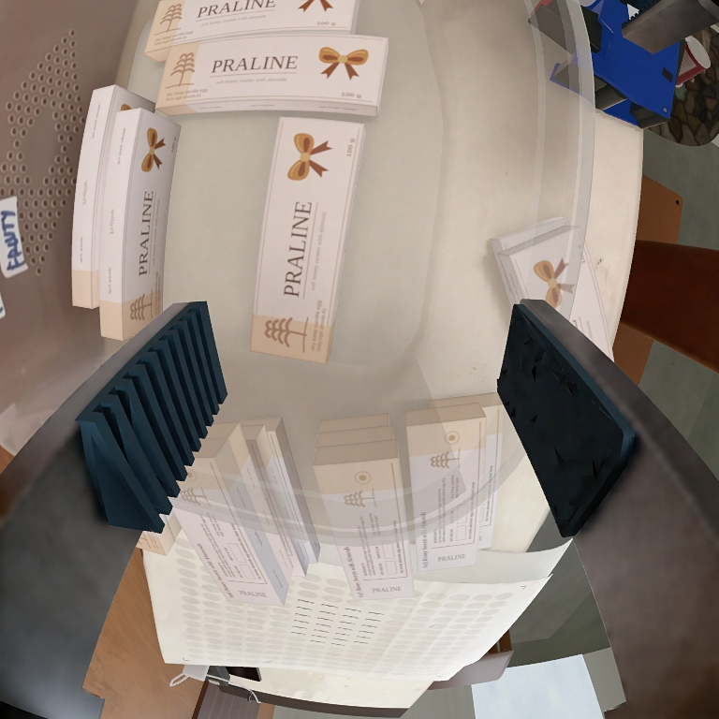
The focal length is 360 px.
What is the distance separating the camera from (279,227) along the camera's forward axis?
201mm

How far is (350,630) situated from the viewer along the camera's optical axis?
0.368 meters

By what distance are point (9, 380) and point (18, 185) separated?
0.401 feet

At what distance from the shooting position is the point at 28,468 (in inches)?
1.08

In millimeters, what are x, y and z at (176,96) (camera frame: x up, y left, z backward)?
(175, 122, -171)

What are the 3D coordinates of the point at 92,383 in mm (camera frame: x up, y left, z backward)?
(-4, 40, -43)

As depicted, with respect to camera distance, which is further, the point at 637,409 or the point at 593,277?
the point at 593,277

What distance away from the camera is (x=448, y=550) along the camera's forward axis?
258 mm

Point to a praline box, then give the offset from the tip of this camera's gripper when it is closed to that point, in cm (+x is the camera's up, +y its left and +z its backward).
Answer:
(236, 84), offset (17.1, 7.7, -9.4)

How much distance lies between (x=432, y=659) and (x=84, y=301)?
609 millimetres

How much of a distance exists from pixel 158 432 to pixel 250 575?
0.231m

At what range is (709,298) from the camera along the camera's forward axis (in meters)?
0.269

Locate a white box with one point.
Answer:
(123, 293)

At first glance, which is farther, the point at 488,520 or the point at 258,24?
the point at 488,520

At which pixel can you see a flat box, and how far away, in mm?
(313, 207), 196 mm

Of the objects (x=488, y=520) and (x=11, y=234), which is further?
(x=488, y=520)

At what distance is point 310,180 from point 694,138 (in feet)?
2.829

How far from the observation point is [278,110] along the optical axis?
192mm

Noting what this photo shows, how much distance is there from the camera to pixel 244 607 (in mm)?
357

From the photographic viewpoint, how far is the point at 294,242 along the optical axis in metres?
0.204
